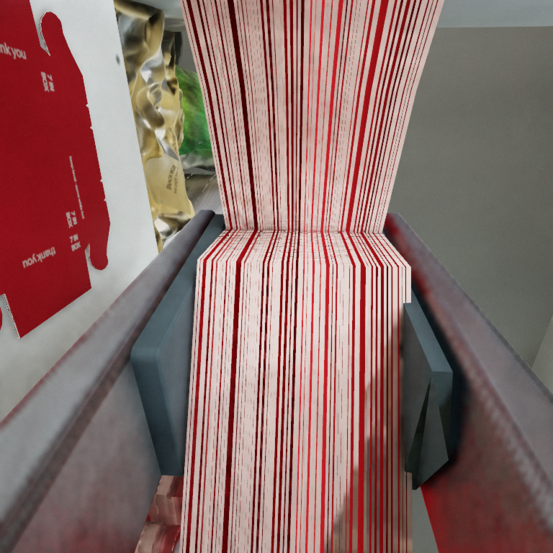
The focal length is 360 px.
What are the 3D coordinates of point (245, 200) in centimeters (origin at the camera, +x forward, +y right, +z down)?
(6.2, -0.5, -1.3)

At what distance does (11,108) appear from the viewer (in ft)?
0.958

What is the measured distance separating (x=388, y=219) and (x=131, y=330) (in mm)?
50

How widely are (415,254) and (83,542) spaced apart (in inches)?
2.04

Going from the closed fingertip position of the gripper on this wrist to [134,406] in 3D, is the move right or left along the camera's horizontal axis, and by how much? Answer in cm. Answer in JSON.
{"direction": "left", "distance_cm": 2.0}

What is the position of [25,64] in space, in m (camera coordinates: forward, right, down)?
(0.306, -0.211, -0.178)

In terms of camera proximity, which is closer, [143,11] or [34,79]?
[34,79]

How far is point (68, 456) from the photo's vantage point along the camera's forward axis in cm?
2.8

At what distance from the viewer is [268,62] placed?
0.148 ft

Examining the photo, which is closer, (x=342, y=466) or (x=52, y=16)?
(x=342, y=466)

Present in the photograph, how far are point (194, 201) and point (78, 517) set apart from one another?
3.838ft

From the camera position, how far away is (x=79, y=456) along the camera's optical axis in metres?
0.029

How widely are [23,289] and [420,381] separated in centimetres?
35.4

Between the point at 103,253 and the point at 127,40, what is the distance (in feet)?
1.267

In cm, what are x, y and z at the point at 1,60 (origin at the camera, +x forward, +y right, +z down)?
(28.1, -21.2, -16.7)

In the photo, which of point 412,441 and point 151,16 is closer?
point 412,441

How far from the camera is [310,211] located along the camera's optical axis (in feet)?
0.205

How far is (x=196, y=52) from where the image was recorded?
45 millimetres

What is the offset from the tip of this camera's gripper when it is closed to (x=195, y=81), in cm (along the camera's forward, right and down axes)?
(113.9, -27.5, -65.1)

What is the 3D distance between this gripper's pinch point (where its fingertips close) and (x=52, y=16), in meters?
0.412

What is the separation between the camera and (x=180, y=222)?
856mm

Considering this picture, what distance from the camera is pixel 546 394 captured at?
0.032 meters

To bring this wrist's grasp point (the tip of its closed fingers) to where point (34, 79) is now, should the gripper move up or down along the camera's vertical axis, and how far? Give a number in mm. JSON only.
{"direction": "up", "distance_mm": 168}

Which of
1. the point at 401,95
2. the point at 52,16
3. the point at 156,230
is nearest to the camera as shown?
the point at 401,95

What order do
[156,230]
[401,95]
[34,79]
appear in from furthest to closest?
[156,230], [34,79], [401,95]

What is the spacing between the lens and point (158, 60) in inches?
24.96
